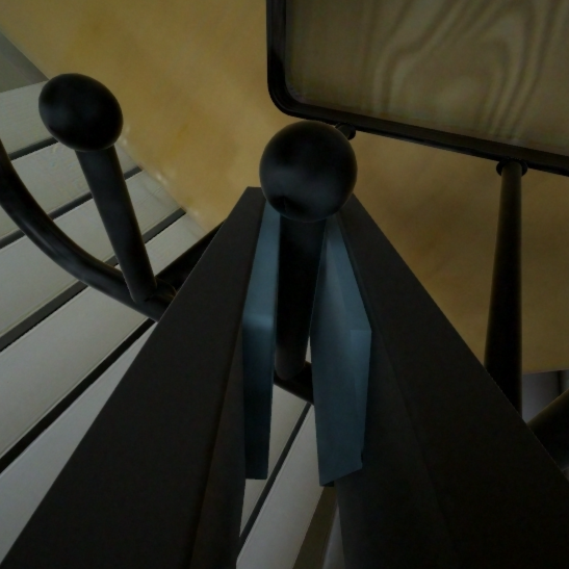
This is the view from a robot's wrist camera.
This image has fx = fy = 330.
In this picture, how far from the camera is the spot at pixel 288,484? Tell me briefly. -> Around 16.2 inches.
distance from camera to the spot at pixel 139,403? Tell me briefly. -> Depth: 0.9 inches.
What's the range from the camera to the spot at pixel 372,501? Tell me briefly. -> Its depth is about 1.2 inches.
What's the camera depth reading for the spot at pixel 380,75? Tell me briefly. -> Around 6.9 inches.
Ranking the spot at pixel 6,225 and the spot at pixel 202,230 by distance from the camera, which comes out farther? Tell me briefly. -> The spot at pixel 202,230 is deeper.
